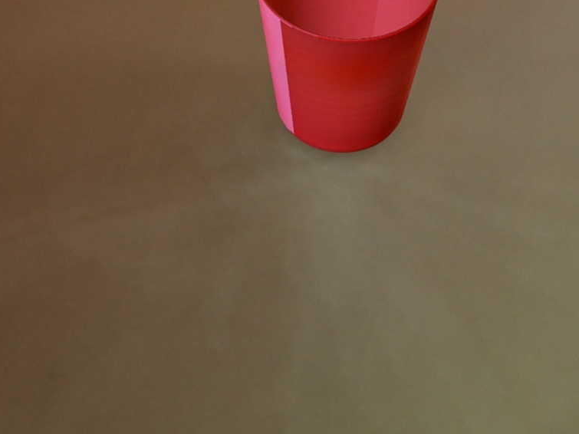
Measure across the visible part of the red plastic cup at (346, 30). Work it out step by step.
Actual size ≈ 7.0 cm
Edge pixels: (259, 4), (421, 53)
Apparent size = √((421 - 259)² + (53 - 4)²) = 169 px
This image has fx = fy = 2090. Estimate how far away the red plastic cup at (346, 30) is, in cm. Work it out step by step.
Distance from the camera = focal length · actual size / apparent size = 2090 · 7.0 / 169 = 86.6 cm
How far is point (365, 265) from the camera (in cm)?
85.6
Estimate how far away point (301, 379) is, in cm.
81.9
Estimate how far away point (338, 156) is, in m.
0.894
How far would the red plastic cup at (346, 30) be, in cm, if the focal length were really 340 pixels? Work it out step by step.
Distance from the camera = focal length · actual size / apparent size = 340 · 7.0 / 169 = 14.1 cm
